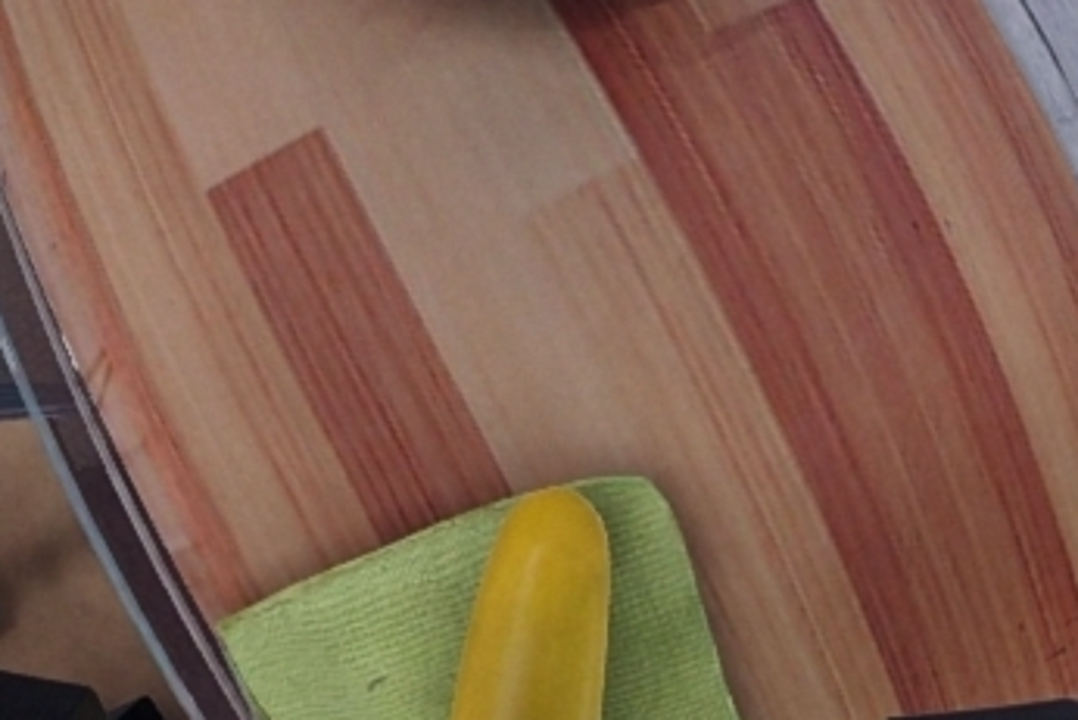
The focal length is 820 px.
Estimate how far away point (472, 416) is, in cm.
17.3
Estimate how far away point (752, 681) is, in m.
0.176
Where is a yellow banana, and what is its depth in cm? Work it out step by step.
Location: (543, 590)
Edges: (458, 667), (604, 677)
Size in pixels = √((604 − 458)² + (677 − 667)²) = 146 px
Physical size ≈ 2.7 cm
Distance = focal length × physical size / size in pixels = 820 × 2.7 / 146 = 15.2 cm
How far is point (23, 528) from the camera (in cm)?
53.0
